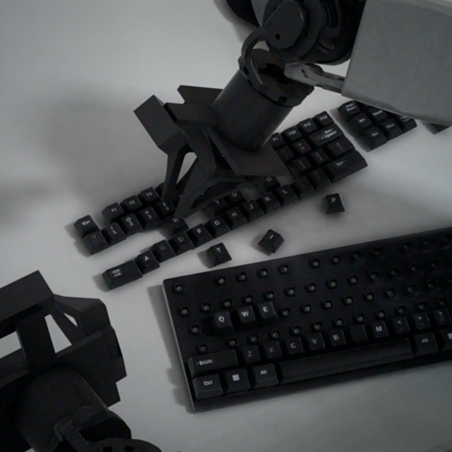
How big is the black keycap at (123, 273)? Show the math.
True size ≈ 3.2 cm
Edge pixels: (104, 281), (138, 268)
Size in pixels = √((138 - 104)² + (281 - 268)²) = 36 px
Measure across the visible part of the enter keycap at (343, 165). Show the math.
True size ≈ 1.8 cm
Edge pixels: (340, 158), (348, 175)
Size in pixels = √((348 - 340)² + (175 - 158)²) = 19 px
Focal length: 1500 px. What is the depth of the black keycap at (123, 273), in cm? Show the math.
Distance = focal length · true size / size in pixels = 1500 · 3.2 / 36 = 133.3 cm
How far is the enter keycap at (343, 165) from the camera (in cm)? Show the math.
Distance = focal length · true size / size in pixels = 1500 · 1.8 / 19 = 142.1 cm
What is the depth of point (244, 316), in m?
1.290
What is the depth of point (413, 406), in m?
1.278
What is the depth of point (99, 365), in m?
1.061
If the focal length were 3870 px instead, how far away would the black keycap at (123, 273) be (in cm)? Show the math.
Distance = focal length · true size / size in pixels = 3870 · 3.2 / 36 = 344.0 cm
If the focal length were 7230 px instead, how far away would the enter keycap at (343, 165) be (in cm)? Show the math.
Distance = focal length · true size / size in pixels = 7230 · 1.8 / 19 = 684.9 cm
